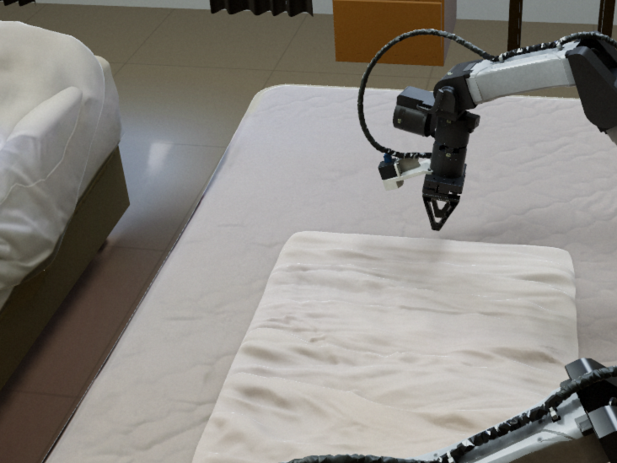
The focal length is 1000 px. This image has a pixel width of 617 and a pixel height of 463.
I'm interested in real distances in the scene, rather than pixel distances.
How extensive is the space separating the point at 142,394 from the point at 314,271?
0.36m

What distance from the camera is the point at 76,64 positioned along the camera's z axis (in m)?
2.42

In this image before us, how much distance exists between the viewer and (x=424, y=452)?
1.32 meters

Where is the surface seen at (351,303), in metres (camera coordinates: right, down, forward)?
(0.069, 0.116, 1.611)

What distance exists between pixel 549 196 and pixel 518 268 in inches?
10.56

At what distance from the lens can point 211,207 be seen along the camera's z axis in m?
1.90

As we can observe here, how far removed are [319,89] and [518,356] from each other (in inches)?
39.95

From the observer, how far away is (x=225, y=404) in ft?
4.72

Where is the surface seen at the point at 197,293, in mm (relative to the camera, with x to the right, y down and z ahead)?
(-184, 102, 1676)

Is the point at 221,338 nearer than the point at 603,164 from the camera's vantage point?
Yes

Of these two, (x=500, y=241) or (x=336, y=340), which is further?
(x=500, y=241)

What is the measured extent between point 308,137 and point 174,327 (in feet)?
2.11

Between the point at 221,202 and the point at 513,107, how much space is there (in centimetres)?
69.7

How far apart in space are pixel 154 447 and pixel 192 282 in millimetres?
380

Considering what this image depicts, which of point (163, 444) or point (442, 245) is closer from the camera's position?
point (163, 444)

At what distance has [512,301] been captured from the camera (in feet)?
5.13

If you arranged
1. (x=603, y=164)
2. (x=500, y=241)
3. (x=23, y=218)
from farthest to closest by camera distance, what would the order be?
(x=23, y=218)
(x=603, y=164)
(x=500, y=241)

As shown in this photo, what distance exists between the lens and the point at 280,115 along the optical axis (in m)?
2.19

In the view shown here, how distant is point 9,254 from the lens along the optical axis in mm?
2088

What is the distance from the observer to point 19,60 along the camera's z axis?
7.721 feet

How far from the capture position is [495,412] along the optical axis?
136.5 cm

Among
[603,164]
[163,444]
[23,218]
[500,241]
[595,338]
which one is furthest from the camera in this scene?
[23,218]

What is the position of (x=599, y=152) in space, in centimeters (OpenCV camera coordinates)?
(58.5, -15.9, 197.1)
